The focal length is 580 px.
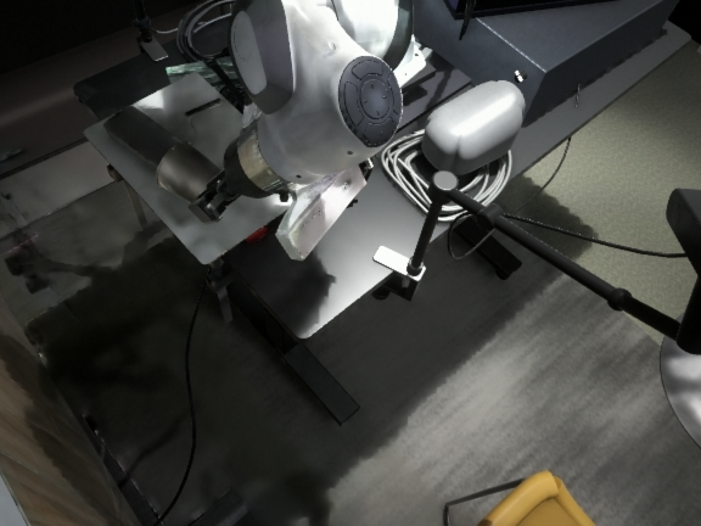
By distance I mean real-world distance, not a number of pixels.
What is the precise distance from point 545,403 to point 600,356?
0.258 meters

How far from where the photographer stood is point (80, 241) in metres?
1.862

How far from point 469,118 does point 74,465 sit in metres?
0.961

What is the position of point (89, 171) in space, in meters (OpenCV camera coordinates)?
(-0.885, -0.312, 2.004)

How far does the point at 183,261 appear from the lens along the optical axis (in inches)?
73.04

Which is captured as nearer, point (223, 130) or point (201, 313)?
point (223, 130)

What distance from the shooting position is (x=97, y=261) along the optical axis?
1.831 m

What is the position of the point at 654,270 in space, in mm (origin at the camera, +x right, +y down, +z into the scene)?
(1051, 28, 1986)

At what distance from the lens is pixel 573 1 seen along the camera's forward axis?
1.005 meters

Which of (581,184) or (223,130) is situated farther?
(581,184)

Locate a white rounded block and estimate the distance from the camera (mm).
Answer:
(495, 105), 882 mm

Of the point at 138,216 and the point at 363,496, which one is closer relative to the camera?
the point at 138,216

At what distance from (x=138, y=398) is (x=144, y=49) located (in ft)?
3.199

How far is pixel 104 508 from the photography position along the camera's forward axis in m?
1.130

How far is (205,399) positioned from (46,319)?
0.530 metres

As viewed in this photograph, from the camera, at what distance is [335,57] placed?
18.48 inches

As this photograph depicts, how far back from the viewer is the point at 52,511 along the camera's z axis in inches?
30.44

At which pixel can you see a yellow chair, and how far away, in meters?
(543, 504), 0.836 meters

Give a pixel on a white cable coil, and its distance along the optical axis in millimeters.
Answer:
(401, 149), 954 millimeters

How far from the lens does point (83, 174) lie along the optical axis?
1.994 meters
